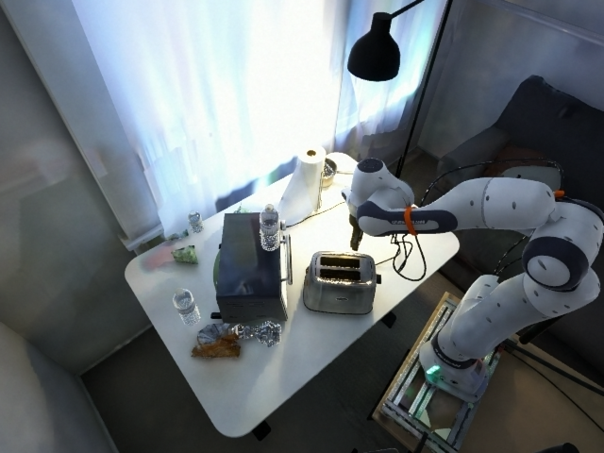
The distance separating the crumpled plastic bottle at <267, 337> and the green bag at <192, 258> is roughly 1.5 feet.
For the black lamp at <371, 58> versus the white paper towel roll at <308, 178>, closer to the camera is the black lamp.
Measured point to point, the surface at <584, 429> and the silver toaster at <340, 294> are 2.9 feet apart.
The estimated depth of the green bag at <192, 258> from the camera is 4.7 feet.
